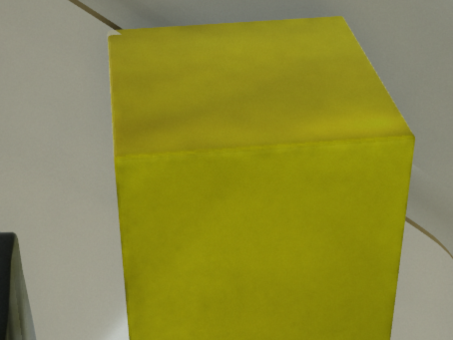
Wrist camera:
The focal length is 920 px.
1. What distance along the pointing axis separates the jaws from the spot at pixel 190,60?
Measured along the approach axis, the fingertips are short of the spot at pixel 190,60 by 13 millimetres.
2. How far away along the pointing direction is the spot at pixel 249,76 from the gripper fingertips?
Measured along the approach axis, the fingertips are short of the spot at pixel 249,76 by 10 millimetres.
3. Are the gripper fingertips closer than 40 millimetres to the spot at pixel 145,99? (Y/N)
Y
